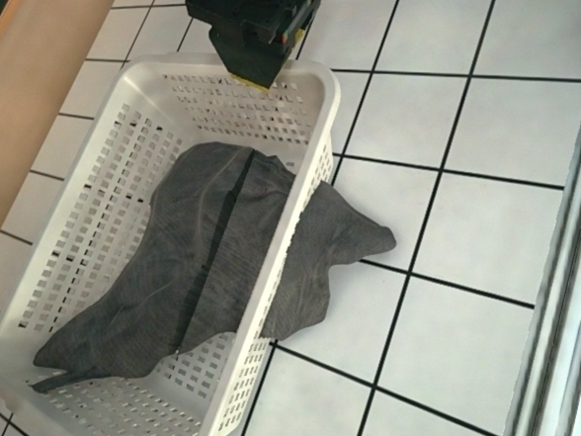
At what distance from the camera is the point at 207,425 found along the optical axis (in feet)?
0.885

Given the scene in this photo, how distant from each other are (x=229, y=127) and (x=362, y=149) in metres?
0.150

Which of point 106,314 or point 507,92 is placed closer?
point 507,92

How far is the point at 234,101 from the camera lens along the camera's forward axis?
0.420 m

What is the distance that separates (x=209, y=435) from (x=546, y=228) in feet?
0.965

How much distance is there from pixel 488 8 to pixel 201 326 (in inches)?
16.09

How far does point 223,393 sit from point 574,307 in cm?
26.0

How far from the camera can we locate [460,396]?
0.306 m

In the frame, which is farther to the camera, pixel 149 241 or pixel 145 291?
pixel 149 241

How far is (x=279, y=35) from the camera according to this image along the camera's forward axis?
11.02 inches

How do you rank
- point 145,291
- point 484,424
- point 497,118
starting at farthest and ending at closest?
point 145,291
point 497,118
point 484,424

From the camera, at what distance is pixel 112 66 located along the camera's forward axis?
657mm

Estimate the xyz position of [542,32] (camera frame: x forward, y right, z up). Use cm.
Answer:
(37.9, 23.2, 17.0)

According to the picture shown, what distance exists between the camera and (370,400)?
332 millimetres

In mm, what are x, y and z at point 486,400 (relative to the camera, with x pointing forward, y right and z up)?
(297, 147, -137)

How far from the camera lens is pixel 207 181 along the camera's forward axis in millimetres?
409

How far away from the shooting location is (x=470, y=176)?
36.1 centimetres
